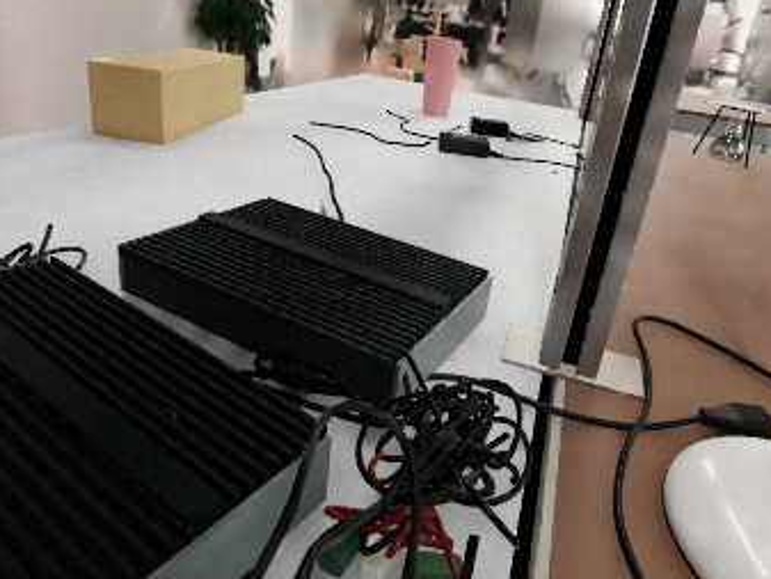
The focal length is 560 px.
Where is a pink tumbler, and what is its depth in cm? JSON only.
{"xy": [442, 58], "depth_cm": 118.7}
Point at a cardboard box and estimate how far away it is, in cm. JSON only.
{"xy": [191, 97], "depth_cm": 80.9}
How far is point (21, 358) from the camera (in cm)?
25.8
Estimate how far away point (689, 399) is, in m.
0.380
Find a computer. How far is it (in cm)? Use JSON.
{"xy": [387, 307], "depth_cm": 35.5}
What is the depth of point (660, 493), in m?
0.298
